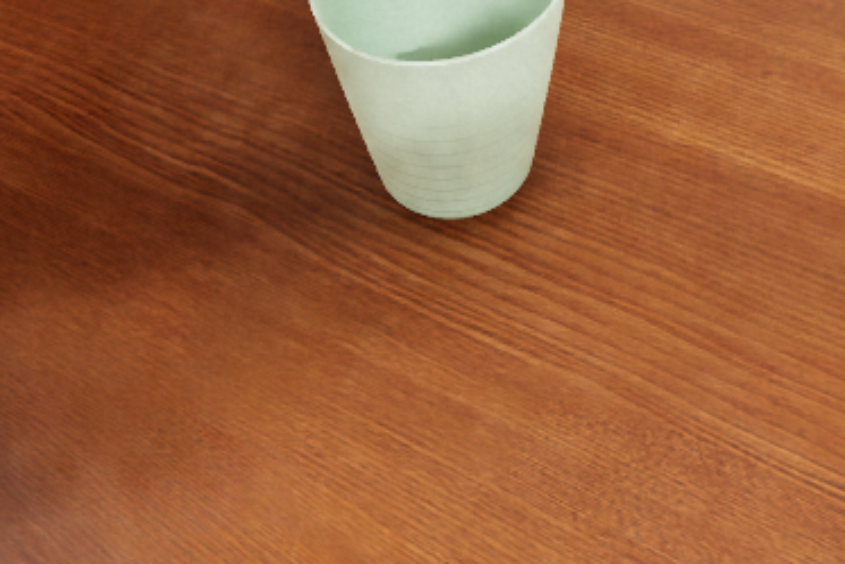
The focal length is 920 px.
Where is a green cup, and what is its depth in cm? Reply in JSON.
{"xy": [438, 105], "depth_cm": 26.5}
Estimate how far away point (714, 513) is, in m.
0.263
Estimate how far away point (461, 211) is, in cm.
31.9
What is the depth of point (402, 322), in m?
0.311
